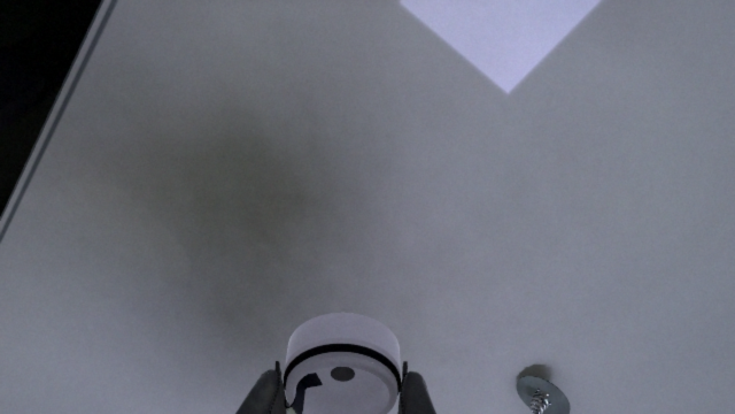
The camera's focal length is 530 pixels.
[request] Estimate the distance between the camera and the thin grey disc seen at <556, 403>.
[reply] 0.218 meters
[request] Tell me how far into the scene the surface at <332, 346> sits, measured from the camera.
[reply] 0.112 meters
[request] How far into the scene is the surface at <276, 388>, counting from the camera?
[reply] 0.110 meters
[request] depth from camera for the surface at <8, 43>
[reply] 0.629 meters
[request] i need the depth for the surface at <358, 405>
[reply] 0.127 meters
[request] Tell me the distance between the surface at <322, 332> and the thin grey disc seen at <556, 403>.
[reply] 0.146 meters
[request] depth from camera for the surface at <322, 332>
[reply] 0.116 meters
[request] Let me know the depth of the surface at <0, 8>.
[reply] 0.606 meters
